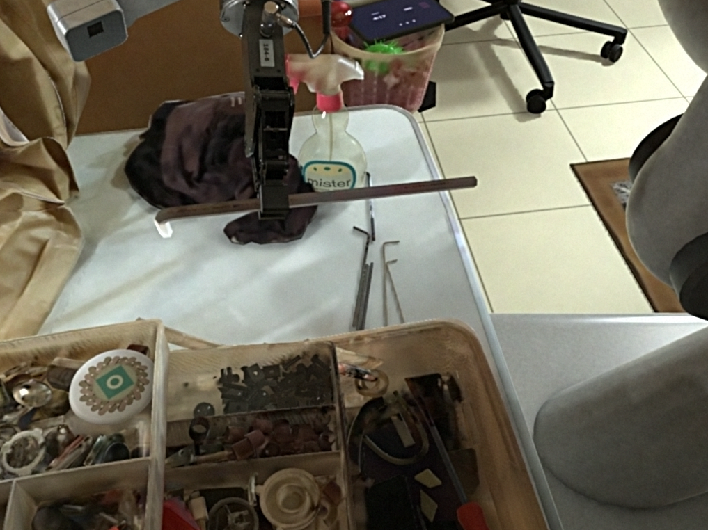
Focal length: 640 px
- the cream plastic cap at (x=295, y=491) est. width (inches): 1.6
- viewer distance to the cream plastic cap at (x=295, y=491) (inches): 17.6
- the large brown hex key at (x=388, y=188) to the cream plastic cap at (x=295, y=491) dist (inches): 8.8
